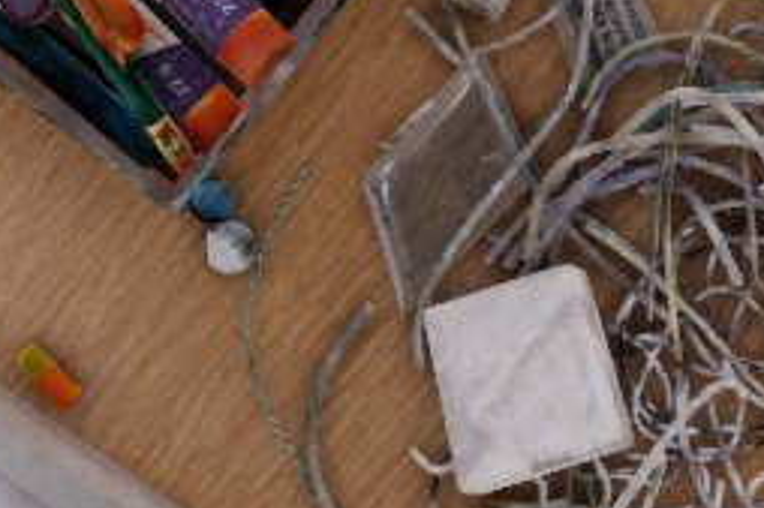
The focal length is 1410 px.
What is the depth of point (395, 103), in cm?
60.6
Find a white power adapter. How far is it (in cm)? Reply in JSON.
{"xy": [539, 362], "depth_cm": 56.5}
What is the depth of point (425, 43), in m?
0.606
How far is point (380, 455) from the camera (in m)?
0.610
